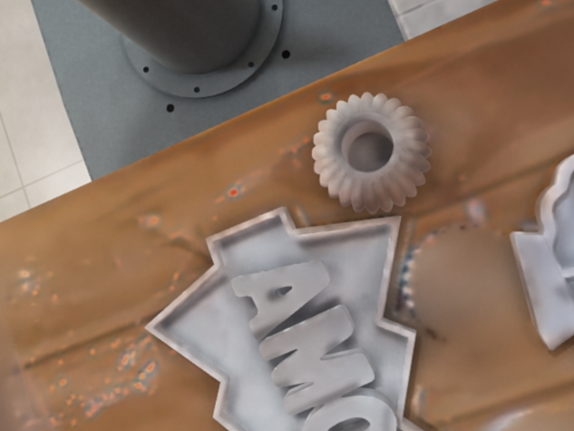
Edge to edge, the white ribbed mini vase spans 48 millimeters.
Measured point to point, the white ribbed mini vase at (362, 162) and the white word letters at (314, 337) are 84 millimeters apart.
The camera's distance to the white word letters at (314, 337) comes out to 270 millimeters.
